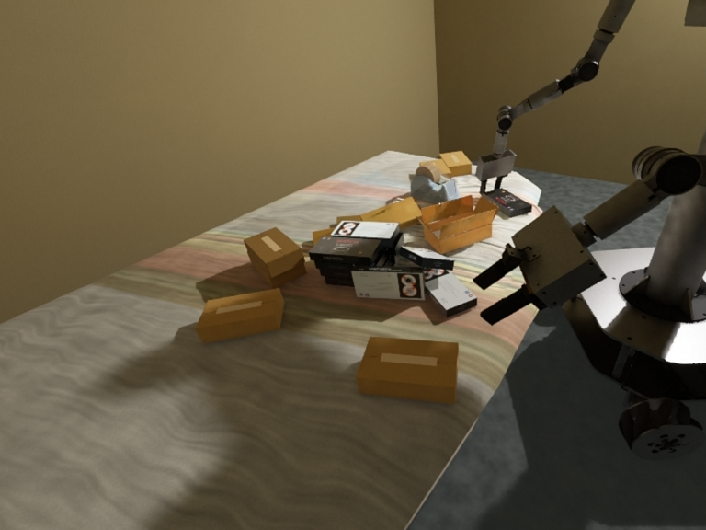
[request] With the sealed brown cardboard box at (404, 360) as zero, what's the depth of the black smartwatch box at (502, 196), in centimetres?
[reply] 60.2
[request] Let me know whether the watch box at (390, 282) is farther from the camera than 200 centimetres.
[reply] nope
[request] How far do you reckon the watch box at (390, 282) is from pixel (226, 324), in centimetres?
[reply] 44.0
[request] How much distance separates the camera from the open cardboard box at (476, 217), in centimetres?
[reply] 109.8
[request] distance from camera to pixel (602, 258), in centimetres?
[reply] 117.5
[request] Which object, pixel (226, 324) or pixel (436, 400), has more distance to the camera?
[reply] pixel (226, 324)
